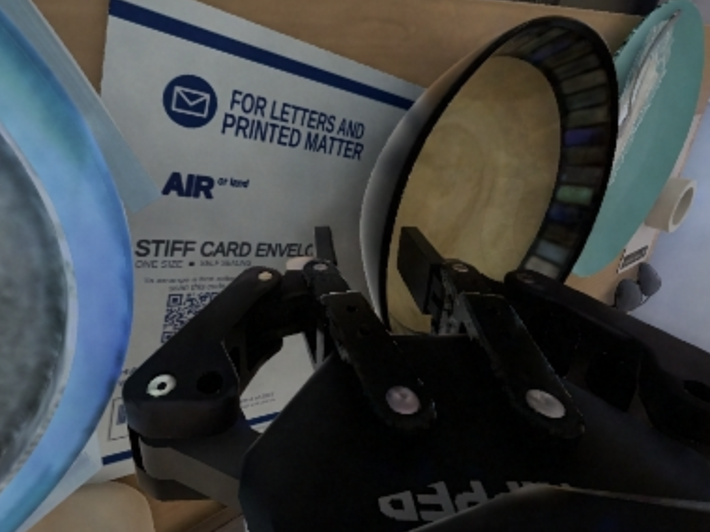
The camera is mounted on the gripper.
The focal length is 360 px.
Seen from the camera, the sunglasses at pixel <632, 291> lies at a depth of 24.0 inches.
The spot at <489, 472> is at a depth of 2.8 inches.
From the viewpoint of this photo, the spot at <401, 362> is 3.2 inches away.
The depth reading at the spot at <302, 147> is 6.9 inches.
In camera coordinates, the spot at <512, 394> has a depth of 3.1 inches.
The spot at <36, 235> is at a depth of 2.6 inches.
